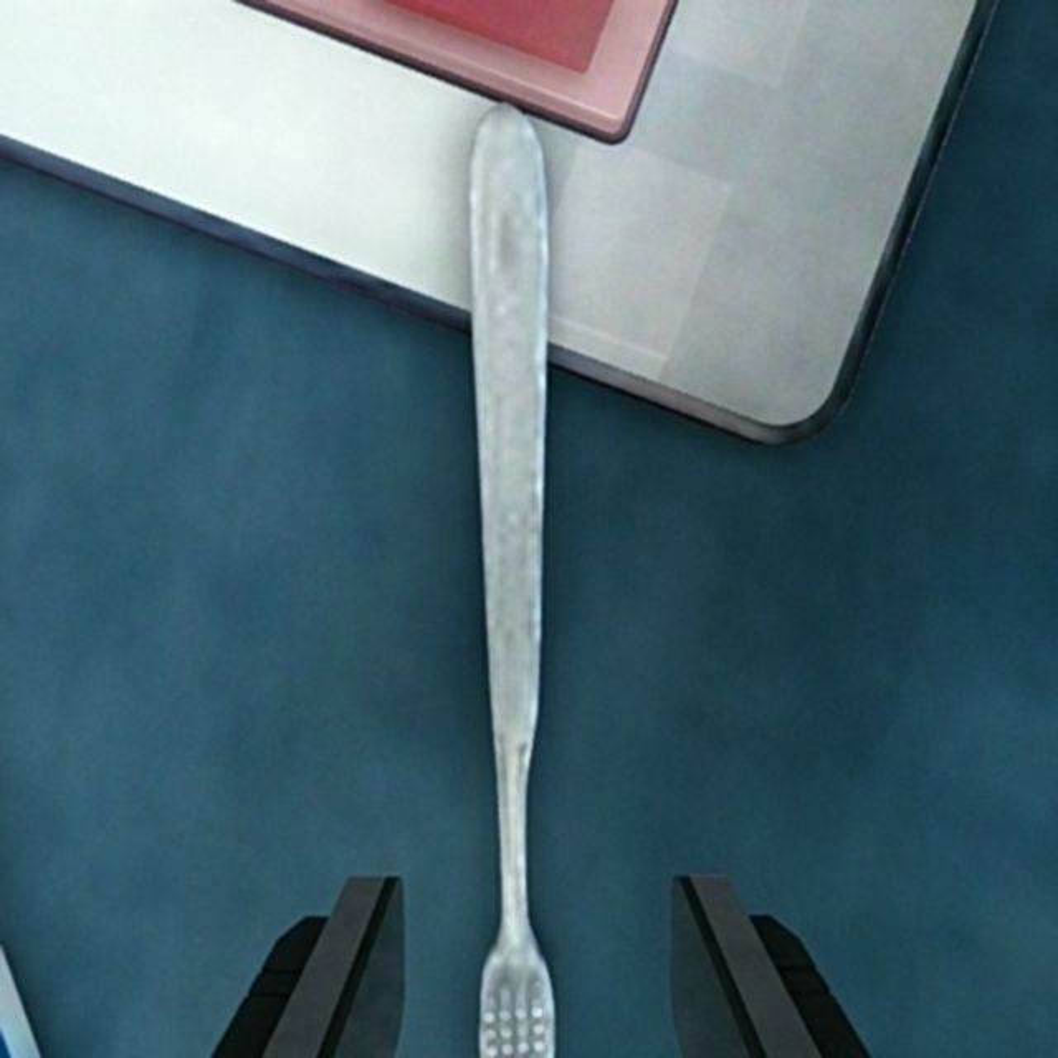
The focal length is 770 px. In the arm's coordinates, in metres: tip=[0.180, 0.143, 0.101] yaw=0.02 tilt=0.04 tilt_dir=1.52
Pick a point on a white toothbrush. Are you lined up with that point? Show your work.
White toothbrush: at (503, 357)
Where the gripper would land: (534, 803)
Gap right in the picture ~ -0.006 m
Gap up in the picture ~ 0.088 m
Picture right, in the arm's axes = (cos(yaw), sin(yaw)) = (cos(0.02), sin(0.02)) = (1.000, 0.020)
Picture up, in the arm's axes = (-sin(yaw), cos(yaw)) = (-0.020, 1.000)
Move = gap right * picture right + gap up * picture up = -0.006 * (1.000, 0.020) + 0.088 * (-0.020, 1.000) = (-0.008, 0.088) m
Goal = tip + move = (0.180, 0.143) + (-0.008, 0.088) = (0.172, 0.231) m
Length of the move = sqrt((-0.008)**2 + 0.088**2) = 0.088 m
Lined up (within 0.02 m)? 0.088 >= 0.02, so no
